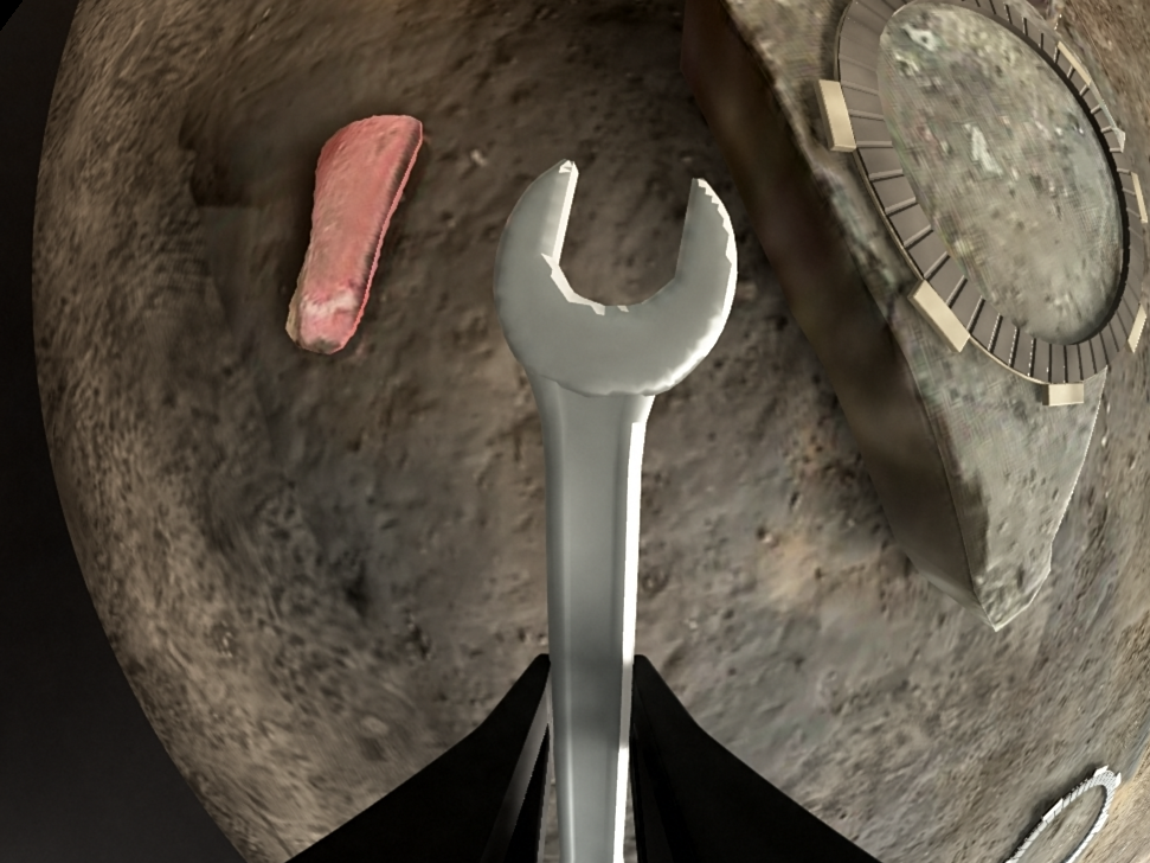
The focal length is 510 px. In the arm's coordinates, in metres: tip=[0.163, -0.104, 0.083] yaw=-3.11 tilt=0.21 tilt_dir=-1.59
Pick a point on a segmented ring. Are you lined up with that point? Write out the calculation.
Segmented ring: pixel (962, 312)
Spot straight below the gripper: (591, 604)
Error right in the picture ≈ 0.074 m
Error up in the picture ≈ 0.080 m
Picture right, in the arm's axes = (cos(yaw), sin(yaw)) = (cos(-3.11), sin(-3.11)) = (-1.000, -0.032)
Picture up, in the arm's axes = (-sin(yaw), cos(yaw)) = (0.032, -1.000)
Move = error right × picture right + error up × picture up = 0.074 × (-1.000, -0.032) + 0.080 × (0.032, -1.000) = (-0.071, -0.082) m
New position = tip + move = (0.163, -0.104) + (-0.071, -0.082) = (0.092, -0.186) m
Length of the move = √((-0.071)² + (-0.082)²) = 0.108 m
Lined up (within 0.02 m)? 0.108 ≥ 0.02, so no
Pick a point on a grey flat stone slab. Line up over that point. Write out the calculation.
Grey flat stone slab: pixel (974, 422)
Spot straight below the gripper: (591, 604)
Error right in the picture ≈ 0.081 m
Error up in the picture ≈ 0.056 m
Picture right, in the arm's axes = (cos(yaw), sin(yaw)) = (cos(-3.11), sin(-3.11)) = (-1.000, -0.032)
Picture up, in the arm's axes = (-sin(yaw), cos(yaw)) = (0.032, -1.000)
Move = error right × picture right + error up × picture up = 0.081 × (-1.000, -0.032) + 0.056 × (0.032, -1.000) = (-0.079, -0.059) m
New position = tip + move = (0.163, -0.104) + (-0.079, -0.059) = (0.084, -0.163) m
Length of the move = √((-0.079)² + (-0.059)²) = 0.099 m
Lined up before the move (within 0.02 m)? 0.099 ≥ 0.02, so no
